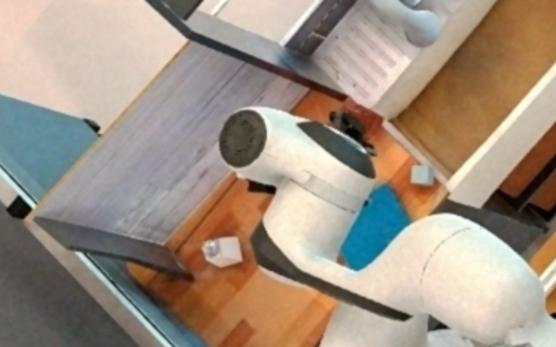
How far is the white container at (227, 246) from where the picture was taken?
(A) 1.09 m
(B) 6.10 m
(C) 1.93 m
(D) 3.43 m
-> (D)
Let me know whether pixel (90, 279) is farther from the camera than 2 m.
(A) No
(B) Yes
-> (B)
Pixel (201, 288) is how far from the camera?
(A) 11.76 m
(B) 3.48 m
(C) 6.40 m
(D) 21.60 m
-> (B)
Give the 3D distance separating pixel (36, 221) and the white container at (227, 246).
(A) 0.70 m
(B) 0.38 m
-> (B)
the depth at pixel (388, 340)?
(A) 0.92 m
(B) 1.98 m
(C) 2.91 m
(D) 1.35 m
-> (C)
